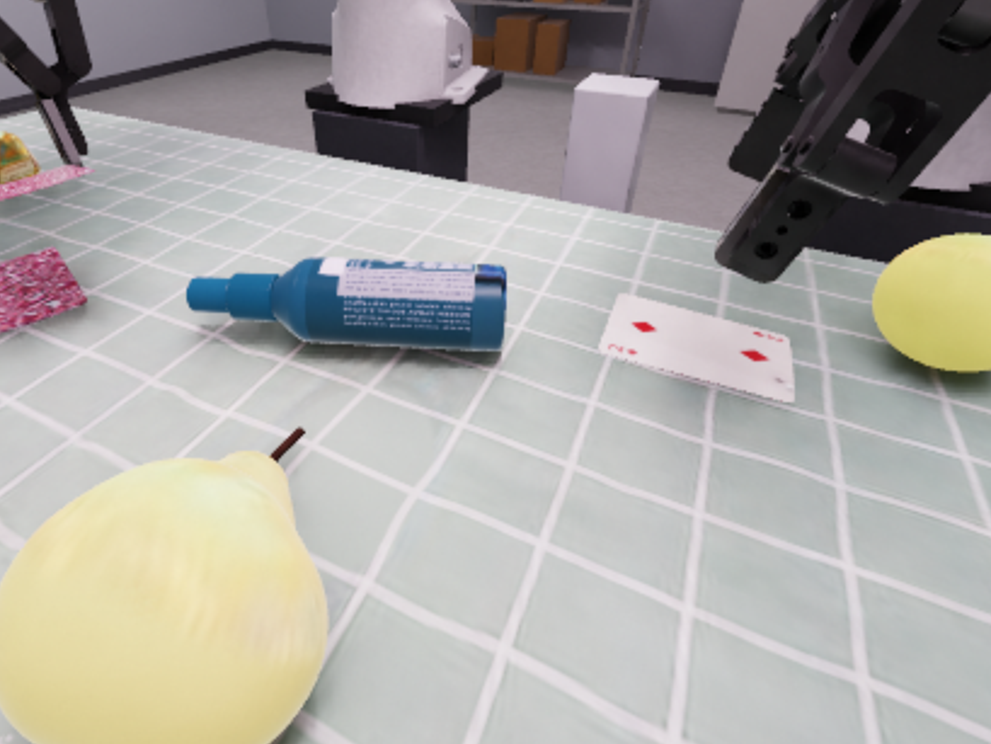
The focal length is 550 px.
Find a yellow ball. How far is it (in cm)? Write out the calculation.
Position in the image: (989, 284)
Opposite edges: (967, 235), (967, 370)
Span in pixels = 370 - 235 = 135 px
Actual span ~ 5.9 cm
Depth = focal length * actual span / span in pixels = 550 * 5.9 / 135 = 24.0 cm
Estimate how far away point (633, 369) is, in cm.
26.5
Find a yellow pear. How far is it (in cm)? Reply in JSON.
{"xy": [163, 662], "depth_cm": 10.6}
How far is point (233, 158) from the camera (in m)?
0.507
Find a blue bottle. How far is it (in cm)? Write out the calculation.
Position in the image: (338, 289)
Opposite edges: (225, 294), (505, 308)
Span in pixels = sqrt((505 - 225)**2 + (308 - 294)**2) = 280 px
Actual span ~ 13.4 cm
Depth = focal length * actual span / span in pixels = 550 * 13.4 / 280 = 26.3 cm
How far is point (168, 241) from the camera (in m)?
0.374
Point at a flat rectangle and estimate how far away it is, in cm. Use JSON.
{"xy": [667, 342], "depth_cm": 27.6}
